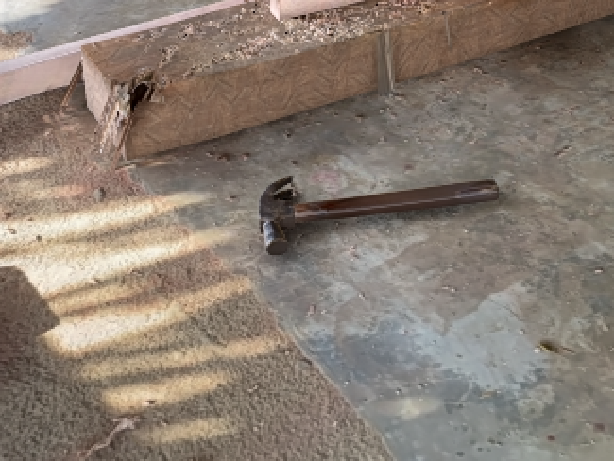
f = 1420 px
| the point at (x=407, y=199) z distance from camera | 1.7 metres |
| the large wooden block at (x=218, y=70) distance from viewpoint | 1.8 metres |
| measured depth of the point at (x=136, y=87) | 1.8 metres |
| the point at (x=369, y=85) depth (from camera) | 2.0 metres |
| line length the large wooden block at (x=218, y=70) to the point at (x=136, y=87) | 0.1 metres |
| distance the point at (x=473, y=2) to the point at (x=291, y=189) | 0.4 metres |
